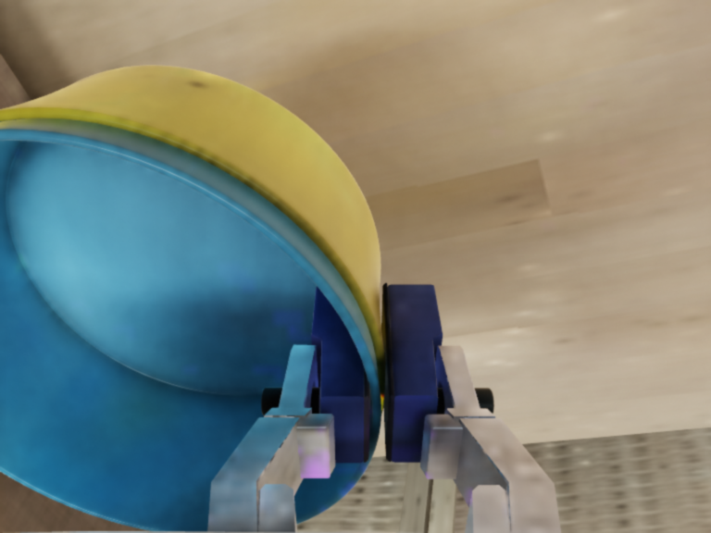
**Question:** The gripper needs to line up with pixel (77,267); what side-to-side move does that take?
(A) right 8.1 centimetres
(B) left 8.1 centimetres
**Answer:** (B)

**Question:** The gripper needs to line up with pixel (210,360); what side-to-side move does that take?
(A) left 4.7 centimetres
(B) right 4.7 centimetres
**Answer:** (A)

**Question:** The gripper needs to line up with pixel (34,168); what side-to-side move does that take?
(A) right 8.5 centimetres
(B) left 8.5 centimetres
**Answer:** (B)

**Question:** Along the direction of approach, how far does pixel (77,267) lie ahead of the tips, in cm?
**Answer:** 2.6 centimetres

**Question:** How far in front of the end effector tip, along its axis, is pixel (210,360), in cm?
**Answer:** 2.0 centimetres

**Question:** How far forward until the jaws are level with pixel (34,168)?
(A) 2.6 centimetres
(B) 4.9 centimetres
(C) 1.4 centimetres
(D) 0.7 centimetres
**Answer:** (A)

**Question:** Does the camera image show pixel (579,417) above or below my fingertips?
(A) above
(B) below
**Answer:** (B)

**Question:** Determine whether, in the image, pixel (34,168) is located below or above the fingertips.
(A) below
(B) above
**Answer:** (B)

